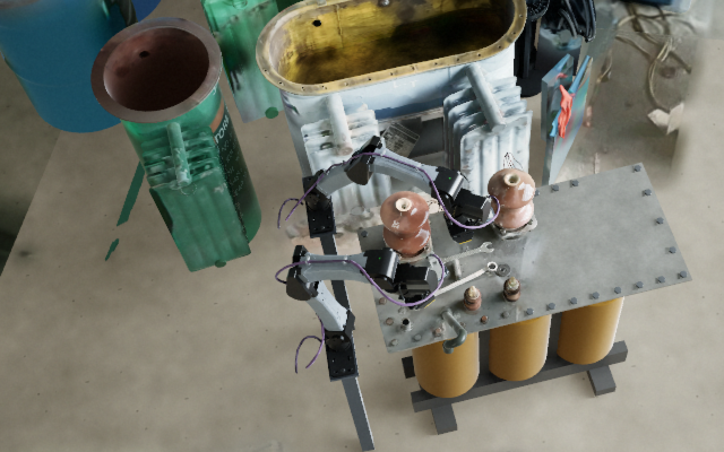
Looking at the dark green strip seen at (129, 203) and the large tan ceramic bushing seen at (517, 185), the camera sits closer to the large tan ceramic bushing.
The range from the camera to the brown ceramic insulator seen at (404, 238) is 3.06 metres.
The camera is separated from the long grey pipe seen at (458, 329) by 2.75 metres.
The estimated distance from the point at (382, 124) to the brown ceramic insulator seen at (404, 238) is 0.66 metres.
